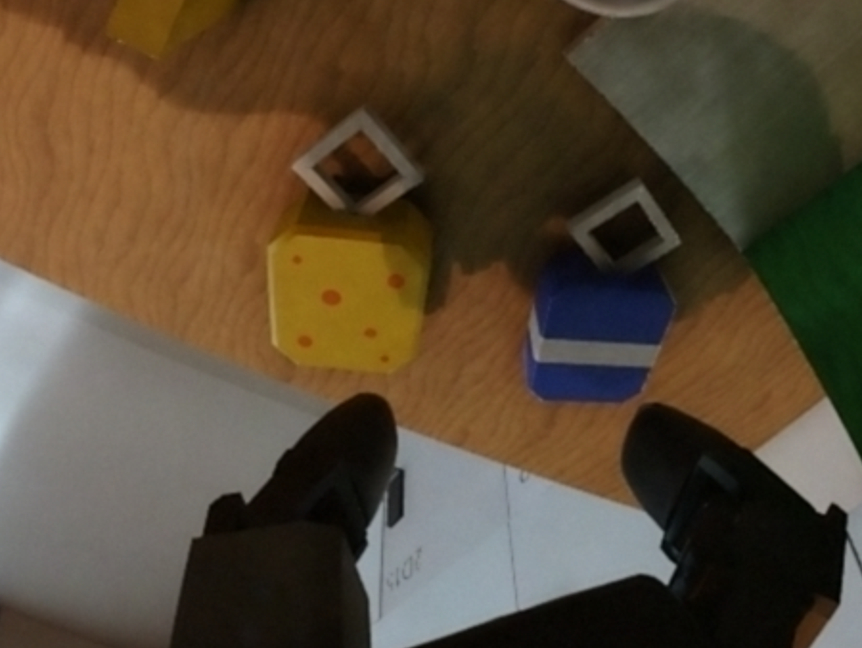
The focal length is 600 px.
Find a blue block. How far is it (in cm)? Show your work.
Pixel: (621, 300)
Edge pixels: (538, 277), (676, 307)
Size in pixels = √((676 - 538)² + (307 - 277)²) = 141 px
True size ≈ 4.4 cm
Distance from the camera = focal length · true size / size in pixels = 600 · 4.4 / 141 = 18.7 cm
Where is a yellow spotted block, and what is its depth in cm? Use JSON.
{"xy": [364, 311], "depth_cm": 16.9}
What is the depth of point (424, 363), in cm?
21.9
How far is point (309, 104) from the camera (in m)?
0.15
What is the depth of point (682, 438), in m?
0.13
